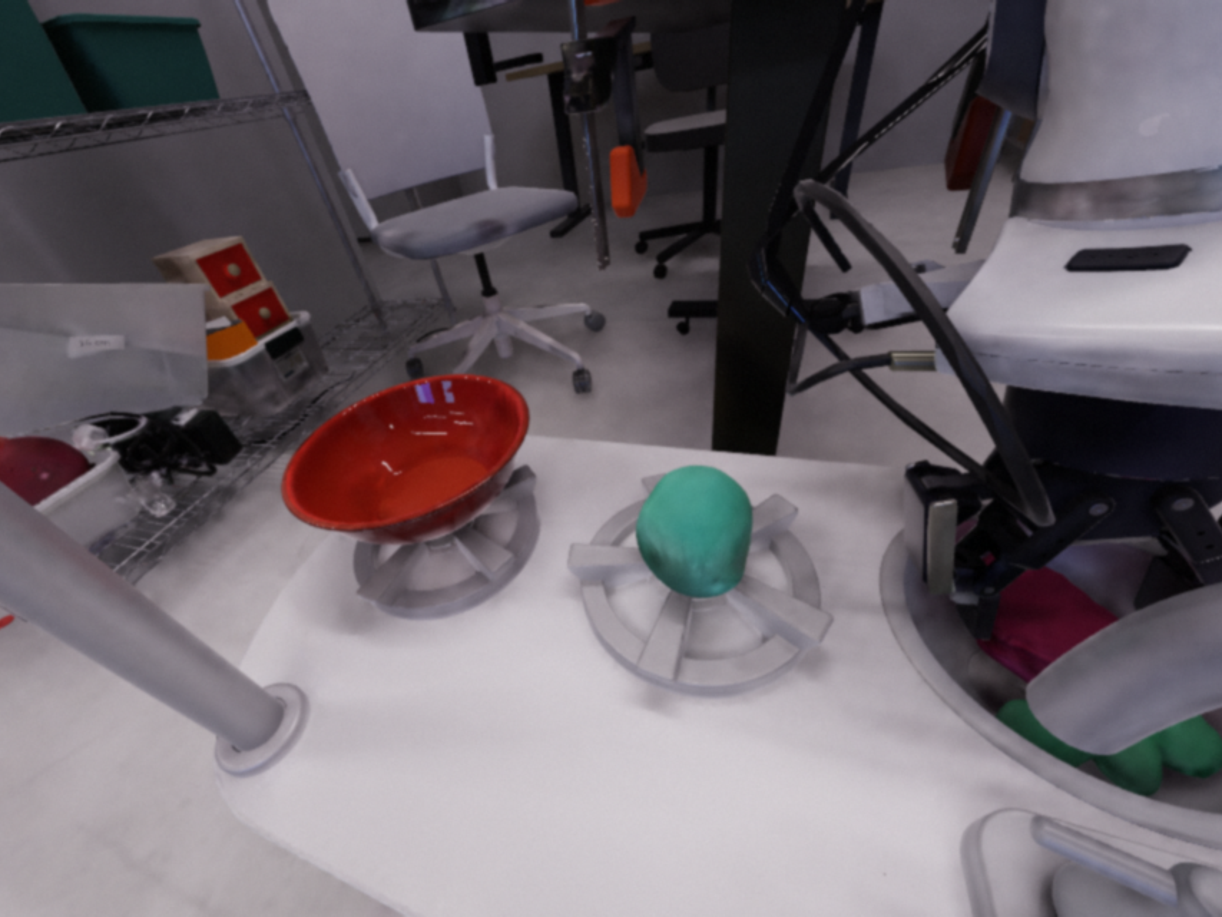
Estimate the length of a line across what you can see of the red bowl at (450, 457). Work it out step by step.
Actual span ≈ 14.7 cm
Opposite edges: (285, 505), (528, 424)
Span in pixels = √((528 - 285)² + (505 - 424)²) = 256 px
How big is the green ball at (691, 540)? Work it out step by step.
Actual span ≈ 6.4 cm
Opposite edges: (680, 594), (708, 465)
Span in pixels = √((708 - 680)² + (594 - 465)²) = 132 px
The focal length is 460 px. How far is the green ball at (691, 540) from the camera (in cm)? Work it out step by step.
Distance = focal length × actual span / span in pixels = 460 × 6.4 / 132 = 22.3 cm
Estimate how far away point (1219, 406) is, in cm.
10.7
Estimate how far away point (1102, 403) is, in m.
0.16
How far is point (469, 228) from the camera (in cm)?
102.4
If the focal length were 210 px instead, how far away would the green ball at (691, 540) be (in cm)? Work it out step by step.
Distance = focal length × actual span / span in pixels = 210 × 6.4 / 132 = 10.2 cm
